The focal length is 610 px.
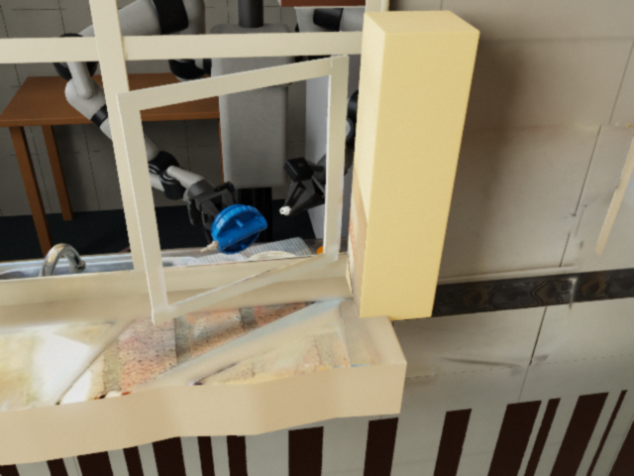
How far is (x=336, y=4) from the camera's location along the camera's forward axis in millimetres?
660

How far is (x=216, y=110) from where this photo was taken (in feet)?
8.391

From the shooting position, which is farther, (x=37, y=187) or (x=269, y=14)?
(x=269, y=14)

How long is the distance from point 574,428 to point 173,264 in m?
0.896

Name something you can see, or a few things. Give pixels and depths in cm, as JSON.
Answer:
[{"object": "chrome tap", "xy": [64, 249], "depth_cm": 92.7}, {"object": "blue filter housing cap", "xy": [237, 218], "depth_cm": 116.5}]

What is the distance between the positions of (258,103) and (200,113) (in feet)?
3.705

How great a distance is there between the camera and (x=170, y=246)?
9.972 feet

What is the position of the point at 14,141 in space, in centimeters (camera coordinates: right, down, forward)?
(-124.8, -39.8, 249.9)

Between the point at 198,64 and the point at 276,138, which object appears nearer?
the point at 198,64

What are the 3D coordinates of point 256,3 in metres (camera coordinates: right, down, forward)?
(-0.138, -0.529, 1.369)

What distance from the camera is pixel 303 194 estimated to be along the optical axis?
1.180m

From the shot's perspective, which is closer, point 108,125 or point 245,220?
point 245,220

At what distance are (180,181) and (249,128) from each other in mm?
316

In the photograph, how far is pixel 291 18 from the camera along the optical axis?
2938 millimetres

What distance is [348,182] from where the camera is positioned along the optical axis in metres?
2.731

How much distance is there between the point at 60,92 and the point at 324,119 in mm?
1180

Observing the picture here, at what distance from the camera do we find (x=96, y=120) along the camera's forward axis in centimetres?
126.2

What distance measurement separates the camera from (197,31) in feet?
4.423
